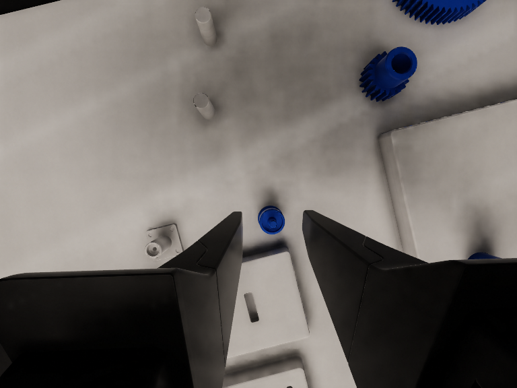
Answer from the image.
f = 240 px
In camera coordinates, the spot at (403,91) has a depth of 5.2 in.
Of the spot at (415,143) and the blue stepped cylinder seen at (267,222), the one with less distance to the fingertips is the blue stepped cylinder seen at (267,222).
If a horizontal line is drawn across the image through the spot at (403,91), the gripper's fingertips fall below it.
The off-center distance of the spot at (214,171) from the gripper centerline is 1.2 in left.
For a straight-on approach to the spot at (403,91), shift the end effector 3.0 in right and 2.2 in up.
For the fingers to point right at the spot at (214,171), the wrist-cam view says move up.
